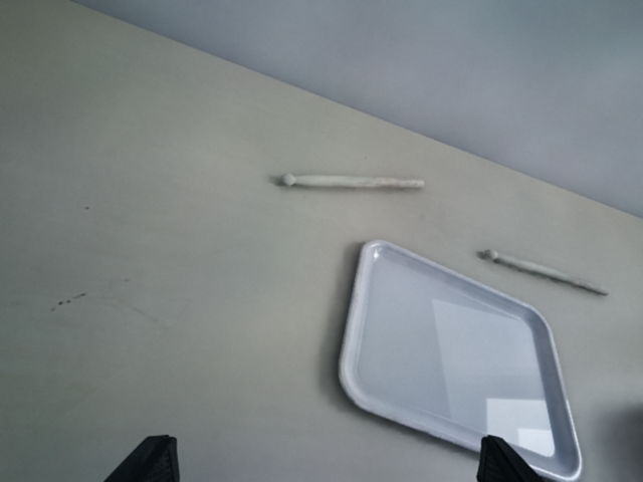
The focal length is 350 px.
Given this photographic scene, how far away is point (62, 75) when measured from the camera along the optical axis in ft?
1.320

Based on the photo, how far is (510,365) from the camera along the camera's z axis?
1.268 ft

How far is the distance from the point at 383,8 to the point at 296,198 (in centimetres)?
30.0

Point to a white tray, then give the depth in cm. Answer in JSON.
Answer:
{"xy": [444, 323], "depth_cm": 38.7}

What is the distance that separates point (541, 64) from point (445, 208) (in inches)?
10.44

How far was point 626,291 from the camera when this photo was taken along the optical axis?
1.870ft

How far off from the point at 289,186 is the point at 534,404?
14.39 inches

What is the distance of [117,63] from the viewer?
1.471ft

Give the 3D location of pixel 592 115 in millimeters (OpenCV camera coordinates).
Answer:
(462, -213, 589)

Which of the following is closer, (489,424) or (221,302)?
(221,302)

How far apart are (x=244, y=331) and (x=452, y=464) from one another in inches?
8.47

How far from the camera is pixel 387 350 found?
340 mm

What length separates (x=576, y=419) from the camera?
0.378 meters

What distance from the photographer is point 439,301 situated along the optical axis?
0.404 m

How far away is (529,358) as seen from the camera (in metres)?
0.402

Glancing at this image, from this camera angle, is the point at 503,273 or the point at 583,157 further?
the point at 583,157

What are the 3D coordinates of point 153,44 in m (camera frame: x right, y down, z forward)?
(-0.244, -0.285, 0.500)

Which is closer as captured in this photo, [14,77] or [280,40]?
[14,77]

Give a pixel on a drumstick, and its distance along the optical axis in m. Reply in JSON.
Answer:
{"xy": [297, 181], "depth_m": 0.425}
